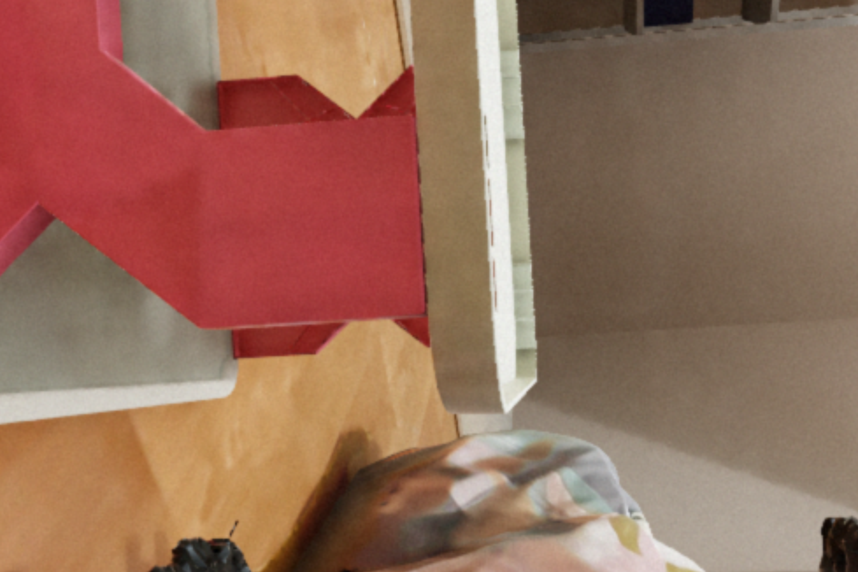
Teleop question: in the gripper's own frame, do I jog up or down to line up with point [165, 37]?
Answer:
Up
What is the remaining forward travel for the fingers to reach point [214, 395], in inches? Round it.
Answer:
10 inches
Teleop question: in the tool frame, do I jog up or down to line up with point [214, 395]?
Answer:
Down
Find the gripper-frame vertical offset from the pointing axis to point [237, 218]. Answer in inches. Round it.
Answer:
1 inch up
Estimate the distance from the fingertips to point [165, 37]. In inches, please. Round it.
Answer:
15 inches
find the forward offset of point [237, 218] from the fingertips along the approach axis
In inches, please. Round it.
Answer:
3 inches
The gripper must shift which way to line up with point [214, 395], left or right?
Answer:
Left
